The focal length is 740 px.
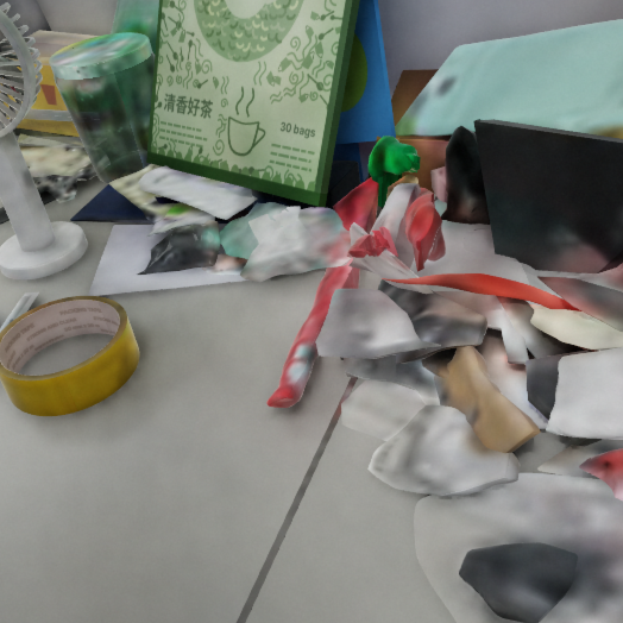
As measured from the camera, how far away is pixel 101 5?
769 mm

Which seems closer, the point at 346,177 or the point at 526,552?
the point at 526,552

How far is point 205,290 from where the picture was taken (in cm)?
54.5

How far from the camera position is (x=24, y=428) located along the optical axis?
0.454m

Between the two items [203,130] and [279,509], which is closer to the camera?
[279,509]

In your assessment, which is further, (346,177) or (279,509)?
(346,177)

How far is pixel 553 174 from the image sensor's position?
0.454 metres

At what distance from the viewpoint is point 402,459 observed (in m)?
0.384

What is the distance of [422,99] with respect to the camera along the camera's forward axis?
598 mm

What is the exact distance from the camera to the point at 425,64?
696 millimetres

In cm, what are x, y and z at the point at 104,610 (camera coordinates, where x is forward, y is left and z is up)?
(34.5, 9.6, -13.9)

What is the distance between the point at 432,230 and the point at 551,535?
0.581ft

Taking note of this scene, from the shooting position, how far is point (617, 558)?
31.7 centimetres

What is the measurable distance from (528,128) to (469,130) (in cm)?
8.5

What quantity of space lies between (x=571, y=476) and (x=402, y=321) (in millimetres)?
131

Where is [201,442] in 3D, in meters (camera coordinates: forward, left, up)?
(0.422, 0.063, -0.075)

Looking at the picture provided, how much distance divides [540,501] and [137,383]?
10.08 inches
